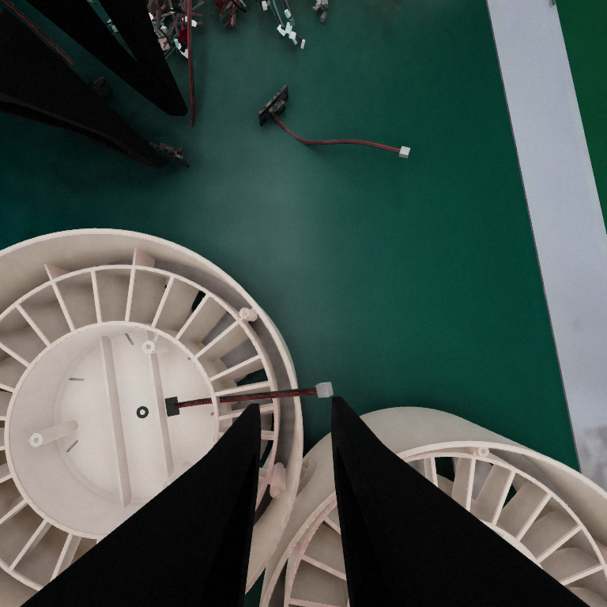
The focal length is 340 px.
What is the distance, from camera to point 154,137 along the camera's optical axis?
0.611 feet

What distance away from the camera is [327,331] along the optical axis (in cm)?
17.9

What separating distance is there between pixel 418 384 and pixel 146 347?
5.17 inches

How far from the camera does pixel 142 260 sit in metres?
0.139

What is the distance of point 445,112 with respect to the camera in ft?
0.634

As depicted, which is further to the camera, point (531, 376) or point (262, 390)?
point (531, 376)

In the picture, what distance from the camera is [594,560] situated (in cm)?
12.8

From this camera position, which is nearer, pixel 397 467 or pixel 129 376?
pixel 397 467

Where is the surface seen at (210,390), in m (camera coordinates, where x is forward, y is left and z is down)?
(0.128, 0.035, 0.032)

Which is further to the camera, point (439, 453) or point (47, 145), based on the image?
point (47, 145)

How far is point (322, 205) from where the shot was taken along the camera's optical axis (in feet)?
0.609

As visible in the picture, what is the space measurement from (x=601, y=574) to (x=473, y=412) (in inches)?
2.79

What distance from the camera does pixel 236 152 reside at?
0.613 ft

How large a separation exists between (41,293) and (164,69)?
0.105 metres

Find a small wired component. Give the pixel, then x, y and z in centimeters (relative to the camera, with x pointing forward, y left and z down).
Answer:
(190,34), at (16.9, 5.6, -13.3)

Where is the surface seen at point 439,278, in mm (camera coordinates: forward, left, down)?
(184, -73, -13)

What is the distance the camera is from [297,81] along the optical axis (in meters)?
0.192

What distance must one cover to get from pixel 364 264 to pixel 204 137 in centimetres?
11.2
